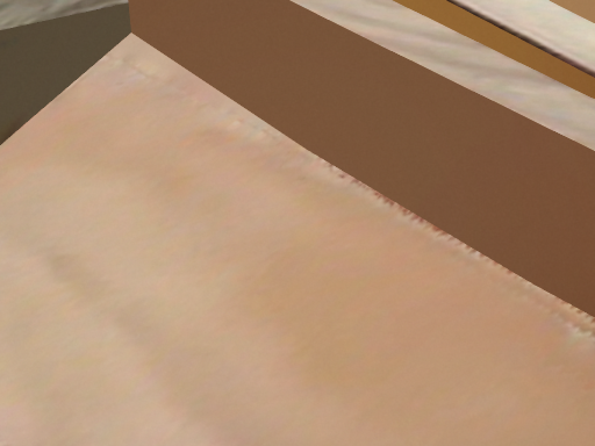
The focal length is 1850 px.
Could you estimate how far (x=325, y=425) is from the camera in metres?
0.41

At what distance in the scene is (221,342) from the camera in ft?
1.41

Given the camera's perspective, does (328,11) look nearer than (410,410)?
No

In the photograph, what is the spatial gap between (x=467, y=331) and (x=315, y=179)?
0.202 feet

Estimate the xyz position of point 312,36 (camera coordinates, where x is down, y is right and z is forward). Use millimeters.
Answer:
(-47, 4, 463)

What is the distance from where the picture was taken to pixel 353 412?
40.7cm

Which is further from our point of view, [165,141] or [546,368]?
[165,141]

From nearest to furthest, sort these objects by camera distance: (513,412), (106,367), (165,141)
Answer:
(513,412)
(106,367)
(165,141)

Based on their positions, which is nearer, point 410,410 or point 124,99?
point 410,410

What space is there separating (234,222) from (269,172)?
0.63 inches

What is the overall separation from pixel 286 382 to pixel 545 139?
0.263 feet

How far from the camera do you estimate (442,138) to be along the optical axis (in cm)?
44.4

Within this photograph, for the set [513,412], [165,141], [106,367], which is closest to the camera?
[513,412]

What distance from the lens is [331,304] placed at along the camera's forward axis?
42.5 centimetres

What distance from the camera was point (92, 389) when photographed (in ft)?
1.42

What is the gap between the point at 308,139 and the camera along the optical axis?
1.589ft

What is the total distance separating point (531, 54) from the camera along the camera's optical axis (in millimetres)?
441

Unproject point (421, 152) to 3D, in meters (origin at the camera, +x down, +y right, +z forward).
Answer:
(-0.017, 0.030, 0.452)

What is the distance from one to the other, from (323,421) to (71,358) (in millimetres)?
68

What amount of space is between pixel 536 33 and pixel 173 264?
4.08 inches

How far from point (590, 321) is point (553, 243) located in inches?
1.36

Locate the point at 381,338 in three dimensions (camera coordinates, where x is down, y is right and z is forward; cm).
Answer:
(2.6, 1.9, 41.6)

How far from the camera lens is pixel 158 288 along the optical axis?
44.3 centimetres
